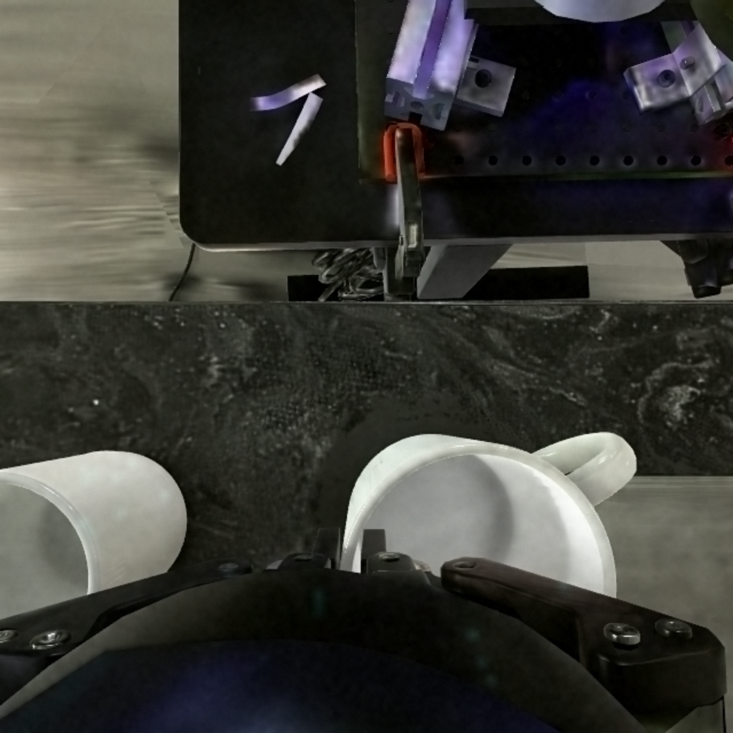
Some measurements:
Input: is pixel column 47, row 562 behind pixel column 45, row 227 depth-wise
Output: No.
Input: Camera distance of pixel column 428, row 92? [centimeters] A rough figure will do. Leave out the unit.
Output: 34
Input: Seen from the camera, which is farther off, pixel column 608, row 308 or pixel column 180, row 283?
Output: pixel column 180, row 283
